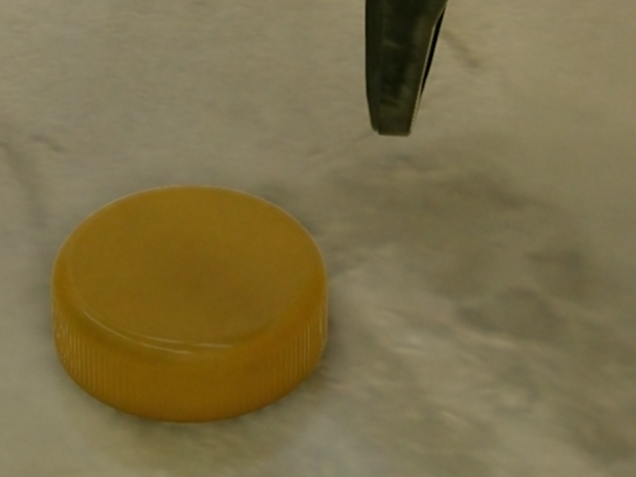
**Would you say the point at <269, 475> or the point at <351, 110> is farther from the camera?**
point at <351, 110>

**Would you say the point at <513, 99> or the point at <100, 425> is farther from the camera?**
point at <513, 99>

**Would you say the point at <284, 55> or the point at <313, 291> is farther from the camera?**
point at <284, 55>

**what depth is the point at <571, 272> at
[millimetres] Just the number.**
377

